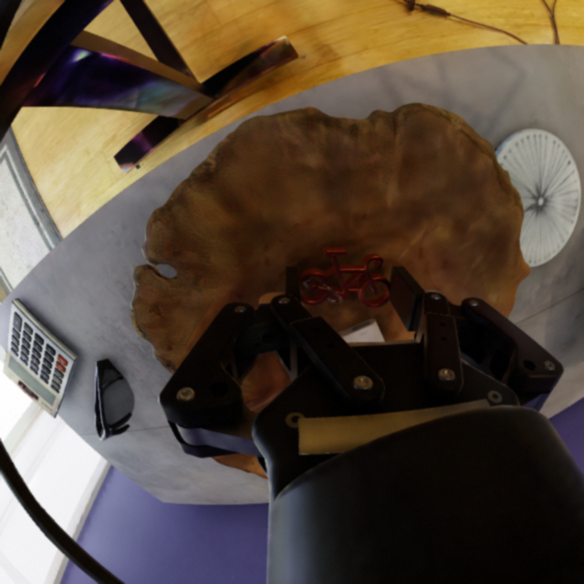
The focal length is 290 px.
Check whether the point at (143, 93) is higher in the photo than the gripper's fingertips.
yes

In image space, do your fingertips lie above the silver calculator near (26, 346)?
yes

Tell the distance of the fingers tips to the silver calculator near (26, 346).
342 mm

